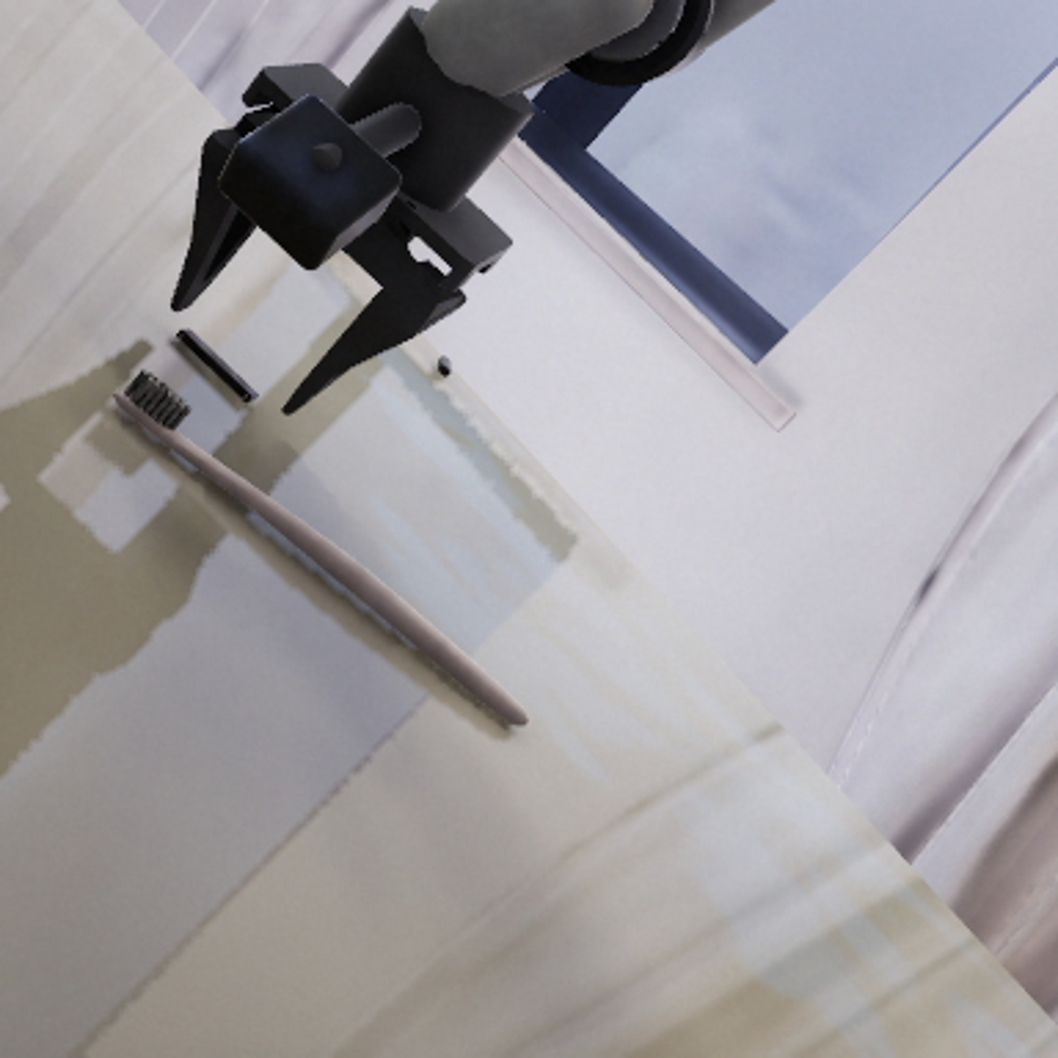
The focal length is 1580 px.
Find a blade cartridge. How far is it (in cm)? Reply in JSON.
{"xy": [243, 387], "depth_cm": 61.5}
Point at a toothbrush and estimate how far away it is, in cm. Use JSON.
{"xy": [136, 398], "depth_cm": 49.2}
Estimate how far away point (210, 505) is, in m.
0.49
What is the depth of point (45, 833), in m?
0.28
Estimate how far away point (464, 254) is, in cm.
54.5
